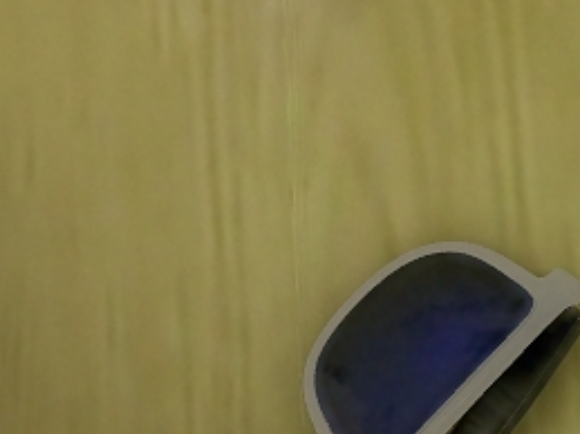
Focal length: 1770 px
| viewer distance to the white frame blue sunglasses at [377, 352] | 403 mm |
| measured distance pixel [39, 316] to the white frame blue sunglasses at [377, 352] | 98 mm |
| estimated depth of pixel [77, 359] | 449 mm |
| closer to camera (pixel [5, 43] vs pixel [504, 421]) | Pixel [504, 421] |
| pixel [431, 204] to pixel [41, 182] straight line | 103 mm |
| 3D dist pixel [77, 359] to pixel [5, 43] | 89 mm |
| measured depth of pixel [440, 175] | 437 mm |
